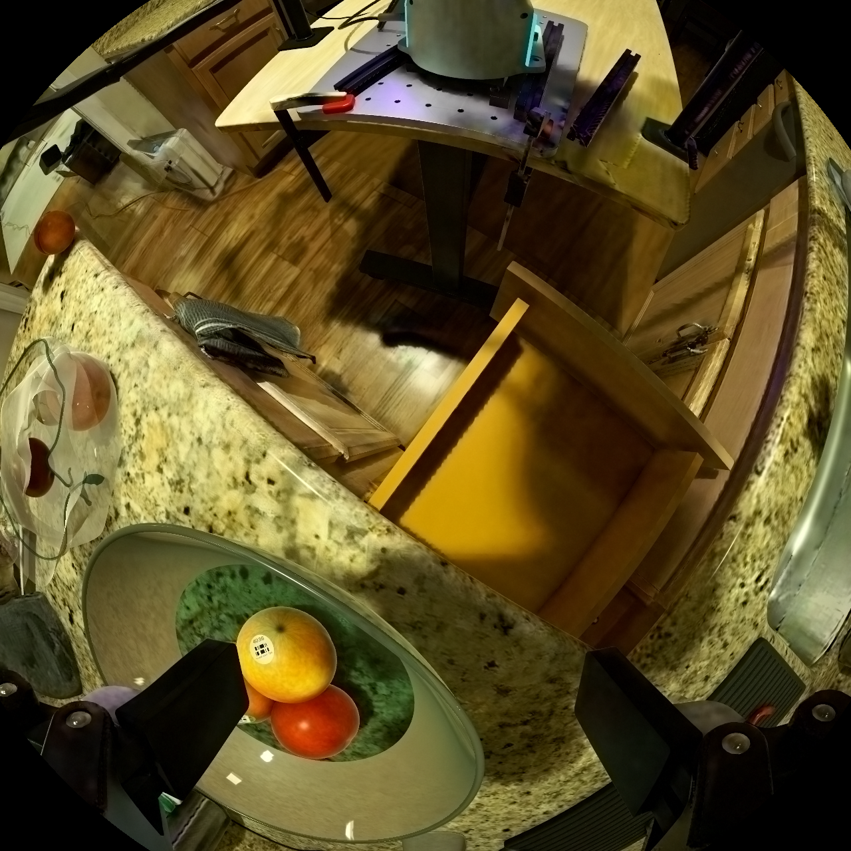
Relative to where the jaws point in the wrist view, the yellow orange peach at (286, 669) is three inches down.
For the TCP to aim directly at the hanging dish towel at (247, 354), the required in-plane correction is nine inches to the left and seven inches up.
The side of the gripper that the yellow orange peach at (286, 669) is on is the left.
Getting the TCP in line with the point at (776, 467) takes thirteen inches to the right and one inch up.
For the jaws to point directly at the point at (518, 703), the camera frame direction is down.
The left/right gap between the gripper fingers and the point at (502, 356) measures four inches to the right.
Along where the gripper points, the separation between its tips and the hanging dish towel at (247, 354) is thirteen inches.
